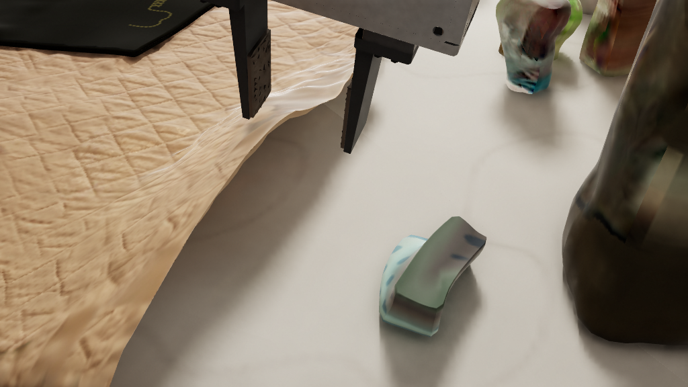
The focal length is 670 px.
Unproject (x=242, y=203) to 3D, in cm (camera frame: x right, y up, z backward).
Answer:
(-7.1, -0.7, -46.9)

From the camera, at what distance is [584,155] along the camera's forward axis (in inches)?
21.28

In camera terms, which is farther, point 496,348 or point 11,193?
point 11,193

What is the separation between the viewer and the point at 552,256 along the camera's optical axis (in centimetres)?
44.5

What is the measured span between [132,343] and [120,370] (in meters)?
0.018

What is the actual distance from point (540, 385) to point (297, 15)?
47.1 centimetres

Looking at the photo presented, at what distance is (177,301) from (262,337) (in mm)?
58

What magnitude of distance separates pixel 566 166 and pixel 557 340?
181 mm

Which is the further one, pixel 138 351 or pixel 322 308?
pixel 322 308

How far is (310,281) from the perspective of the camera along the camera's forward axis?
41.5 cm

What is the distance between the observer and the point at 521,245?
1.482 ft

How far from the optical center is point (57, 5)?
26.43 inches

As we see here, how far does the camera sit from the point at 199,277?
41.2 centimetres

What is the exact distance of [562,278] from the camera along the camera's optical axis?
429mm

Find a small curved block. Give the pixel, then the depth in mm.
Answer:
[435, 272], 383 mm

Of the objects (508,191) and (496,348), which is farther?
(508,191)

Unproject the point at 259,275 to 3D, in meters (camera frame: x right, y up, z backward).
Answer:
(-0.052, -0.051, -0.416)

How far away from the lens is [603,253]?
390 mm
